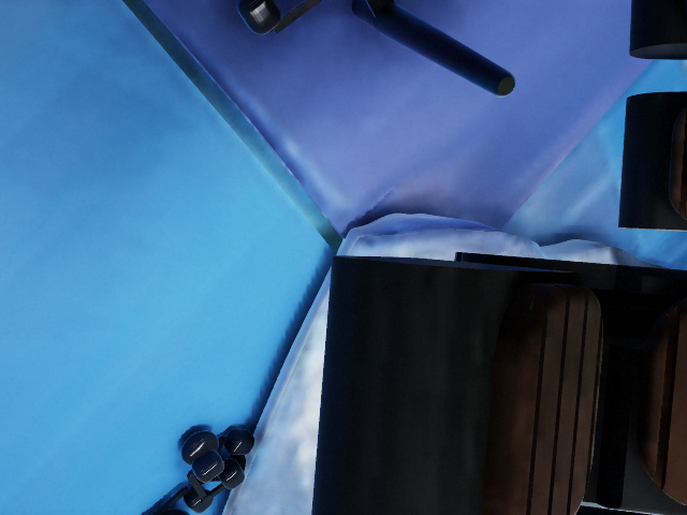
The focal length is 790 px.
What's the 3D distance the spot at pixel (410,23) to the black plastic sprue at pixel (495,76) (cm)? Approx. 2.8 cm.
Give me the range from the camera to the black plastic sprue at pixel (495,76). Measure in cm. Approx. 11.2 cm.
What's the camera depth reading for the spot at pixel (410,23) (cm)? Approx. 13.4 cm.
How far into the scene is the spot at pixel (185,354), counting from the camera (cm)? Approx. 18.1 cm.
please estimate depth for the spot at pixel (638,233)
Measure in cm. Approx. 26.5 cm.
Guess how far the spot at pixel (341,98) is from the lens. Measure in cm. Approx. 16.4 cm.
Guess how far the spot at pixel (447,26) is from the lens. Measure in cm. Approx. 17.0 cm.
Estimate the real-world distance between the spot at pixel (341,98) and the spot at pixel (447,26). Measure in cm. Approx. 2.9 cm.
